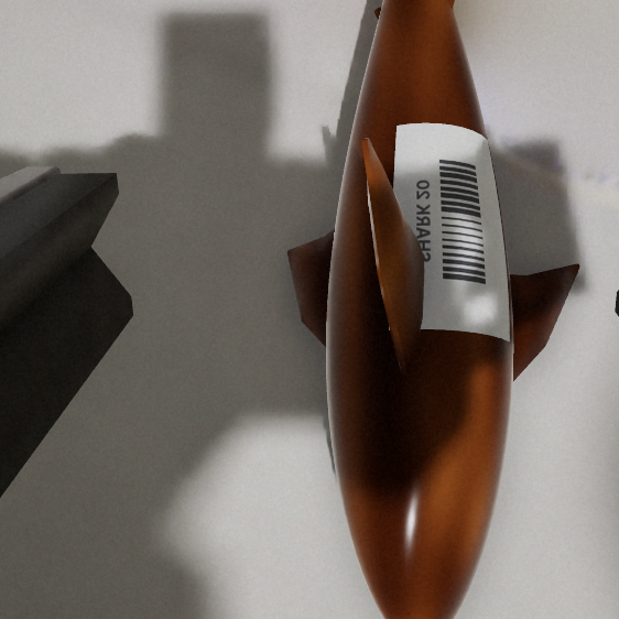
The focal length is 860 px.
From the viewpoint of this photo, the surface at (457, 577) is 6.1 in away.
Relative to the camera, the brown wooden shark @ (446, 281) is deeper than the surface at (31, 310) by 2.5 in.
The picture puts the surface at (522, 369) at a depth of 7.1 in.
The estimated distance from the brown wooden shark @ (446, 281) to the surface at (478, 215) is 0.6 in.
The depth of the surface at (426, 76) is 6.9 in.
Looking through the camera, the surface at (478, 215) is about 6.4 in away.
The surface at (355, 237) is at a depth of 6.6 in.
A straight line from the surface at (31, 310) to the surface at (522, 369) would be 4.6 in long.
